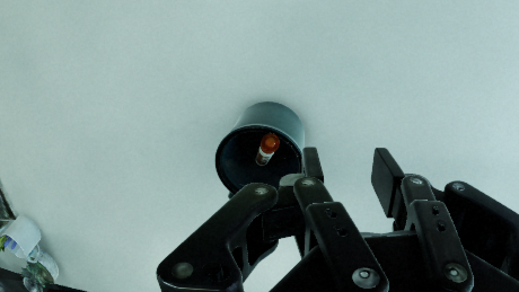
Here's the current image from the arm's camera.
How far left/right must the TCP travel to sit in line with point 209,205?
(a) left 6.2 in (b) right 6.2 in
a
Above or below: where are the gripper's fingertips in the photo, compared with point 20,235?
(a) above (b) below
a
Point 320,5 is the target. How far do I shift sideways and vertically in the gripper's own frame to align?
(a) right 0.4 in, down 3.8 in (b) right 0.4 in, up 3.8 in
b
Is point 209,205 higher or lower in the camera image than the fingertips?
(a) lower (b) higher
a
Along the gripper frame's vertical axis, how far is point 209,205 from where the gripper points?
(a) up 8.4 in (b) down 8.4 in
b
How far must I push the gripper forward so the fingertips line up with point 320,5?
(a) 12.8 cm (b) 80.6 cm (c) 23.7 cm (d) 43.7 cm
c
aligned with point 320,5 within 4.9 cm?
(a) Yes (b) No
b
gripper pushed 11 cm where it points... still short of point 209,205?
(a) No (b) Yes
b
